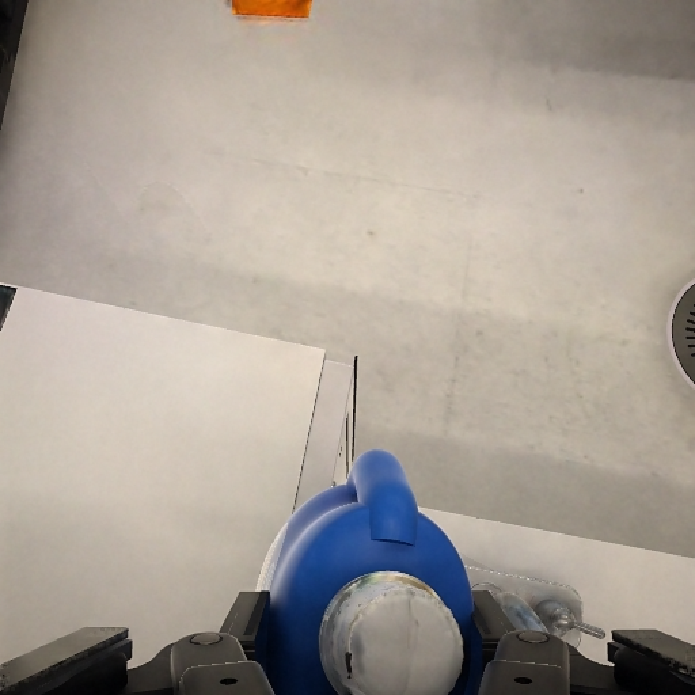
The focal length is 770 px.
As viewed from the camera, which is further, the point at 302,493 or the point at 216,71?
the point at 216,71

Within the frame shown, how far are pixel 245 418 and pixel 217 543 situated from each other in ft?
0.153

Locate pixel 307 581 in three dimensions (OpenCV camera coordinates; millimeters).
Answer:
(-8, 47, 153)

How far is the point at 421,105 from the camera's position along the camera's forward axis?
4.212 feet

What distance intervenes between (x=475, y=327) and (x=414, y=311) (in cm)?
9.6

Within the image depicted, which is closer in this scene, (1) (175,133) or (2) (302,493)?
(2) (302,493)

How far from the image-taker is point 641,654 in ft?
0.410

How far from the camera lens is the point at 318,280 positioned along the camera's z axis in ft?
3.887

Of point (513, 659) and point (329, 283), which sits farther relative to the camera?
point (329, 283)

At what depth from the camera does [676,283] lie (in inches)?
46.76

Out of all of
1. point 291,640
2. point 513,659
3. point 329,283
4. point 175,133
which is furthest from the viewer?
point 175,133

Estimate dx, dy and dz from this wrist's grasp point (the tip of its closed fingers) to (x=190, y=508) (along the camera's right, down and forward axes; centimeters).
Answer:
(-6.1, -0.8, 10.2)

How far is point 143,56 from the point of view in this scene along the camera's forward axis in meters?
1.310

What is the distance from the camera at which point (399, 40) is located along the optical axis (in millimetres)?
1324

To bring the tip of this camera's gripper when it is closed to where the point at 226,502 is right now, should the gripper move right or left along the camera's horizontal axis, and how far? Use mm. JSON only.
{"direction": "left", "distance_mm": 48}

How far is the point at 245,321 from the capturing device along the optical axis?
3.817ft

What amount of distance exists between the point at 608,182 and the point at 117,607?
3.778ft

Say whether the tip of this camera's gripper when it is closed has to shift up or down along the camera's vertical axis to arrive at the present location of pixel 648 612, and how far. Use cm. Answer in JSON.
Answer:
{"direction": "down", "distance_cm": 15.1}

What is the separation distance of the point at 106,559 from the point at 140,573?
13 mm

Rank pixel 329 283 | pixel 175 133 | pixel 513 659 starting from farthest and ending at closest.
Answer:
pixel 175 133 > pixel 329 283 > pixel 513 659

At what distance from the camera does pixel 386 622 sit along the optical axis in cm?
12.7

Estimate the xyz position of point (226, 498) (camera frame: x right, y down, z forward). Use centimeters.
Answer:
(-4.5, 5.5, 28.1)

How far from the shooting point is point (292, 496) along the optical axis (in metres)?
0.281

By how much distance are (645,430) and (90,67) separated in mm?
1072

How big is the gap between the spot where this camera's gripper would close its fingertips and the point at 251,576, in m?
0.103

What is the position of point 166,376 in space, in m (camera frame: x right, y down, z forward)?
(-0.070, 0.011, 0.296)

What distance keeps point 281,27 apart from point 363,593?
52.71 inches
